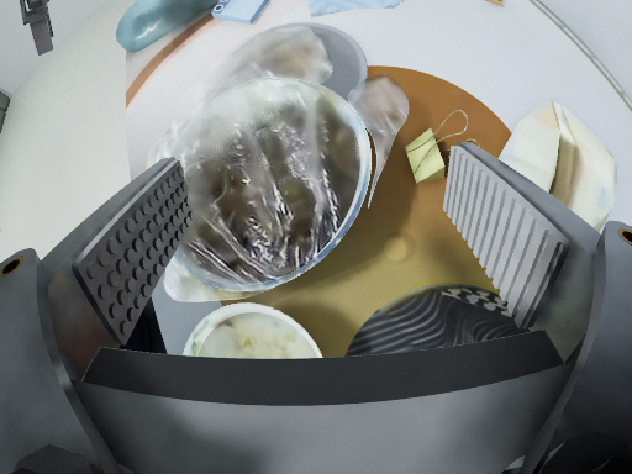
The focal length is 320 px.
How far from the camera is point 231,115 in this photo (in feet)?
0.763

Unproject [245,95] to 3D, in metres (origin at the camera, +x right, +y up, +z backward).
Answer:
(-0.059, 0.117, -0.238)

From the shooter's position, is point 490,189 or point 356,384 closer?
point 356,384

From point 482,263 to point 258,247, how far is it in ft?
0.505

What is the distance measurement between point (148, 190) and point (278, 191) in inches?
5.12

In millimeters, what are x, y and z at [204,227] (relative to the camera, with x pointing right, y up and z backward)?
(-79, 7, -213)

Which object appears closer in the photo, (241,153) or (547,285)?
(547,285)

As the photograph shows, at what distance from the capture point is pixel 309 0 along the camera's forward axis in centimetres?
34.2

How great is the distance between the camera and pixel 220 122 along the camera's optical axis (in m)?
0.235

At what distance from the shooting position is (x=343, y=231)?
0.649 ft

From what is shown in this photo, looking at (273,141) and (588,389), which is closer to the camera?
(588,389)

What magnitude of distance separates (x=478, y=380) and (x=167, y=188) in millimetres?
82

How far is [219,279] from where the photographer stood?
0.214 meters

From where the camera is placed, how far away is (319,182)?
204 mm

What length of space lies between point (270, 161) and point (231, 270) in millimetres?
82

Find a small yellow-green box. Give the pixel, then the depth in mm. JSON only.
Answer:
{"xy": [432, 169], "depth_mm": 240}

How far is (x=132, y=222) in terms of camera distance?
6.2 centimetres

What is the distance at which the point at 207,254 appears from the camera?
0.211 meters
